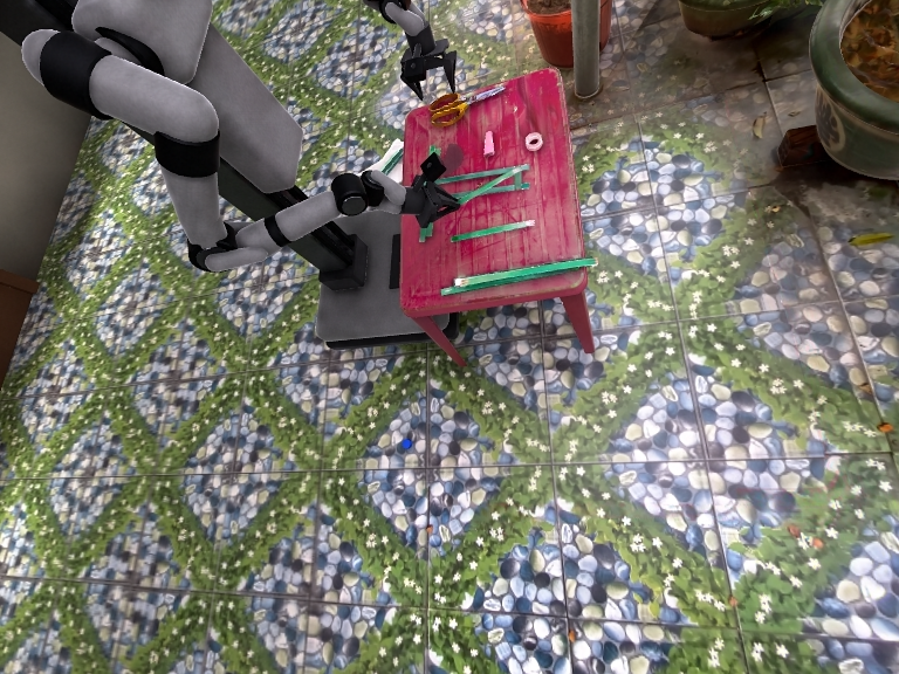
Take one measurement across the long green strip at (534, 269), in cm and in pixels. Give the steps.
True size: about 29.3 cm
Endpoints: (460, 282), (596, 260)
Apparent size = sqrt((596 - 460)^2 + (282 - 260)^2) = 138 px
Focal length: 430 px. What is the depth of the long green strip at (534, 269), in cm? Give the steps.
Distance from the camera = focal length * true size / apparent size = 430 * 29.3 / 138 = 91.3 cm
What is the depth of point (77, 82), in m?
0.584
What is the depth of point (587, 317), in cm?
106.9
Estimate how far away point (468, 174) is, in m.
1.066
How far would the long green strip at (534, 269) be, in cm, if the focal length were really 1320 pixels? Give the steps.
Distance from the camera = focal length * true size / apparent size = 1320 * 29.3 / 138 = 280.3 cm
